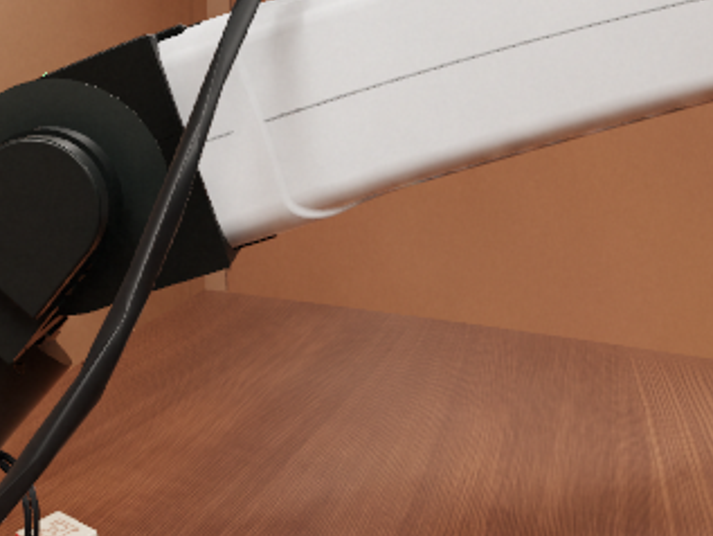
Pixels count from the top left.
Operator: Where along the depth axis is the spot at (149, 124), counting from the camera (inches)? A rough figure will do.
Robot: 7
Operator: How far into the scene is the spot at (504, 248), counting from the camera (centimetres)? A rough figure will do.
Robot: 85
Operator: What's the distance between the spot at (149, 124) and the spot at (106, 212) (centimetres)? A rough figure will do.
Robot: 2
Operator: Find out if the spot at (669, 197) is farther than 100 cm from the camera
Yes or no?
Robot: No
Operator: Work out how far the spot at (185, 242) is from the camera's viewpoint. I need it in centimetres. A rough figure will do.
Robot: 18
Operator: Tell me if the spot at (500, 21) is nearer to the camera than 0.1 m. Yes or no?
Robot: No
